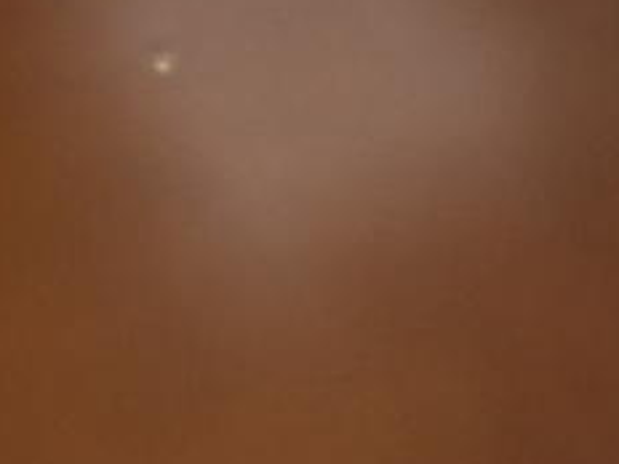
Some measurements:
Measure the straight-line distance from the point at (89, 92) to the point at (46, 172). (Unit: centimetres) -> Around 2.7 cm.
Please give distance of the point at (236, 244) from the point at (284, 110). (Unit: centimetres) -> Around 4.3 cm.
Give the range difference of the point at (585, 20) relative to the point at (222, 404). (Unit: centimetres) -> Around 6.8 cm.
How long would a straight line from the point at (222, 404) to the point at (585, 20) be (centimetres)? -> Around 14.9 cm.
please estimate depth for the point at (46, 172)
(Unit: centimetres) -> Around 45.9 cm.
